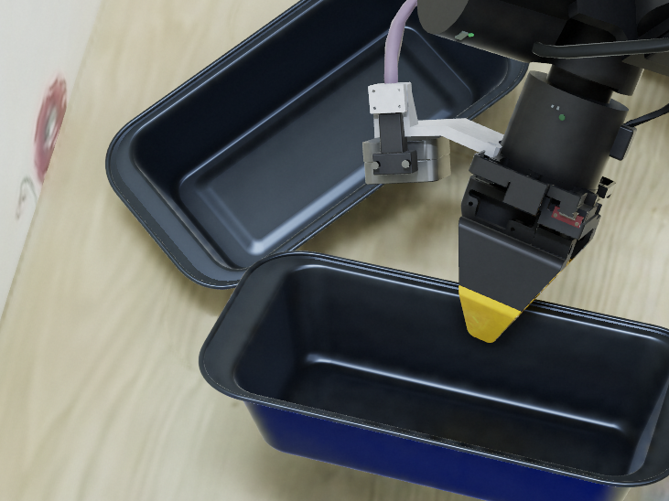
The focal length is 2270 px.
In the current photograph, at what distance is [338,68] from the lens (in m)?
1.43

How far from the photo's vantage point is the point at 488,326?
1.22 metres

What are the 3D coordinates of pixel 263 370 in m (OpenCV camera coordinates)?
(-0.038, 0.065, 1.216)

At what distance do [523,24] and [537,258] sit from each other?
0.13 m

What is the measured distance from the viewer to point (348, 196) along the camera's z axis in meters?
1.34

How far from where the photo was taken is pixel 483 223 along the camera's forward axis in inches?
47.32

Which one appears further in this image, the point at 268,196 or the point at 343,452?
the point at 268,196

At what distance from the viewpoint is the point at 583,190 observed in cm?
118.7

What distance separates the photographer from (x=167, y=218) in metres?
1.34

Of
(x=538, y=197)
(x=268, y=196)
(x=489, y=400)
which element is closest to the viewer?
(x=538, y=197)

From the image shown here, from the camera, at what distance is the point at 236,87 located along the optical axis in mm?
1388

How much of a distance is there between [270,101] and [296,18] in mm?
59

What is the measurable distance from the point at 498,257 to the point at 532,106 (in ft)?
0.27

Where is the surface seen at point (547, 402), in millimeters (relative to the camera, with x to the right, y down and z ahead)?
(116, 83, 1236)

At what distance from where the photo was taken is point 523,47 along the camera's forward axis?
115.8 centimetres

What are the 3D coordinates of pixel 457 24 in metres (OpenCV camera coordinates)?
(0.062, -0.114, 1.138)

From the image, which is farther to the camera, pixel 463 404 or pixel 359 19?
pixel 359 19

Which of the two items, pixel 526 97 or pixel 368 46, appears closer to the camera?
pixel 526 97

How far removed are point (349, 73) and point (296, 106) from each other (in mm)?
39

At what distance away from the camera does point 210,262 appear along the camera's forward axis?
1.32 m

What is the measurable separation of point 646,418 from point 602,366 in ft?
0.12

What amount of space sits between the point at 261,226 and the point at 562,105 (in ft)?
0.89

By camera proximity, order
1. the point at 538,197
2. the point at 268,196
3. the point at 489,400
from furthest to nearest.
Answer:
the point at 268,196
the point at 489,400
the point at 538,197
